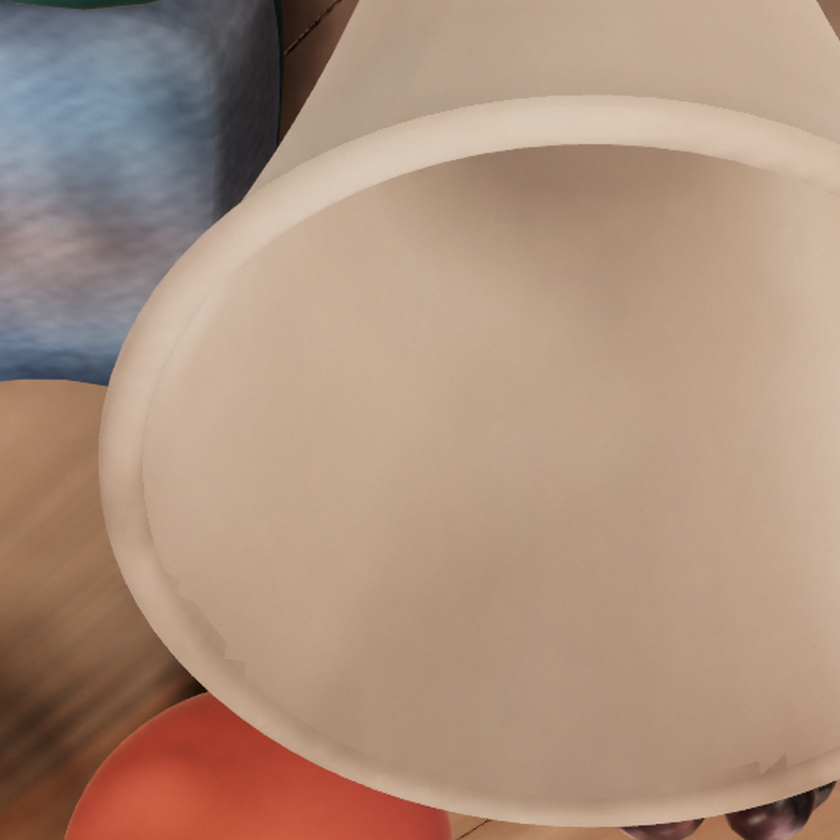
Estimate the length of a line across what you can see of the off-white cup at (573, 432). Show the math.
Actual size ≈ 9.0 cm
Endpoints: (332, 54), (803, 792)
Size in the image = sqrt((803 - 332)^2 + (792 - 54)^2) = 875 px
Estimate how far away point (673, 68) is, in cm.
13.2
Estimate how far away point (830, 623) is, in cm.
18.4
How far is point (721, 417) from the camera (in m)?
0.21
